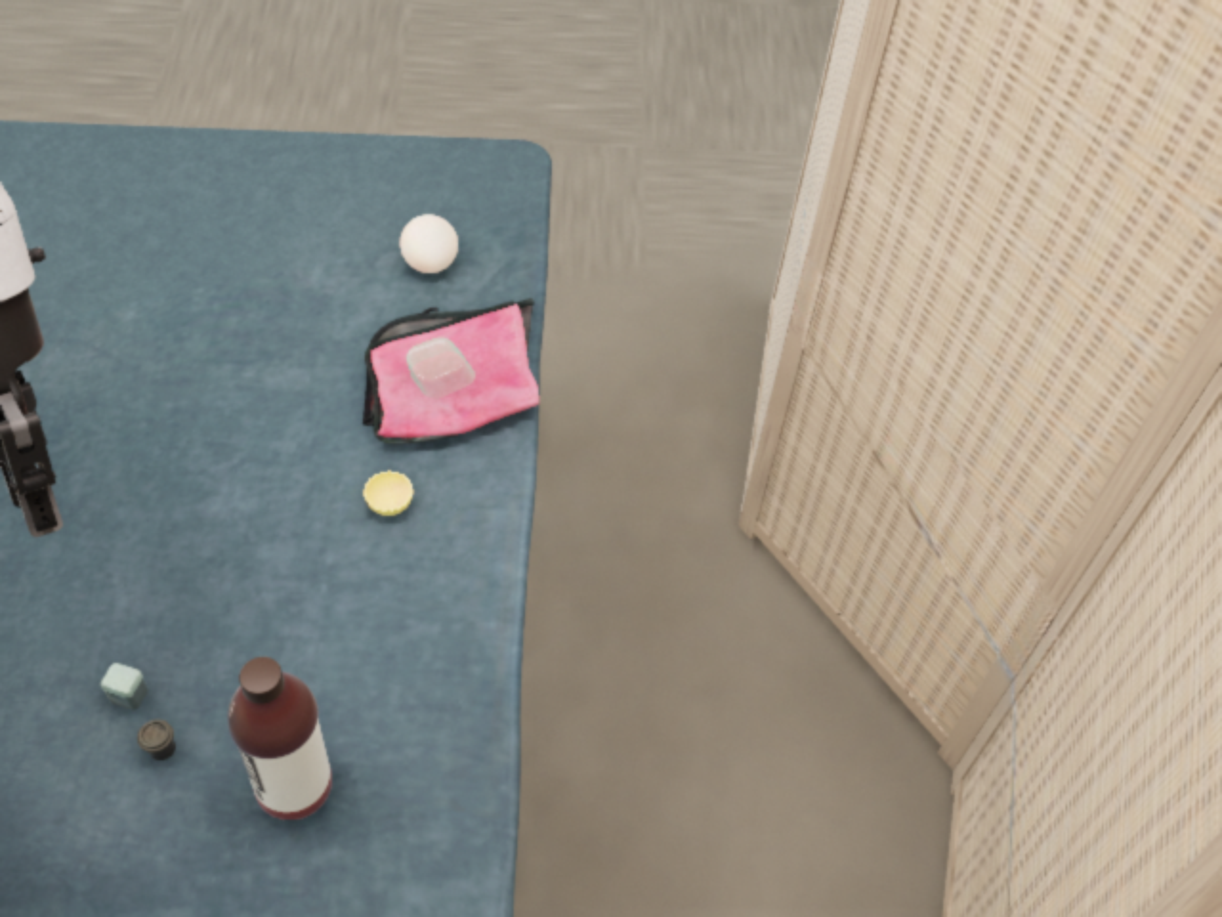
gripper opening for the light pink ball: 0.06 m.
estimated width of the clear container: 0.06 m.
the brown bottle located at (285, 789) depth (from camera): 1.06 m.
